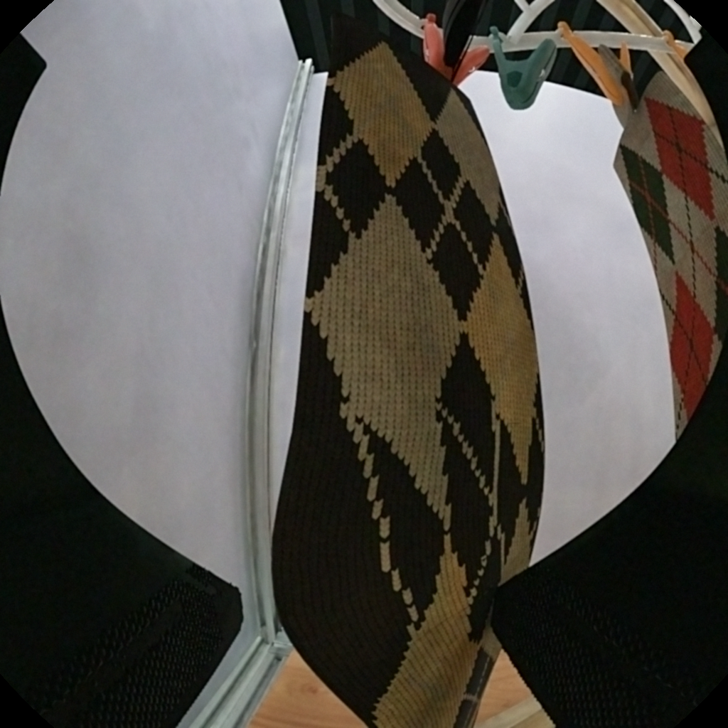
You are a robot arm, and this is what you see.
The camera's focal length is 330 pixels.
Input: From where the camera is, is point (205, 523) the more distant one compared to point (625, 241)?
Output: No.
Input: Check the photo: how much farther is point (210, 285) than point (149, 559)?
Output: Approximately 9.4 inches.
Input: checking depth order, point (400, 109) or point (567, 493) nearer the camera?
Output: Point (400, 109).
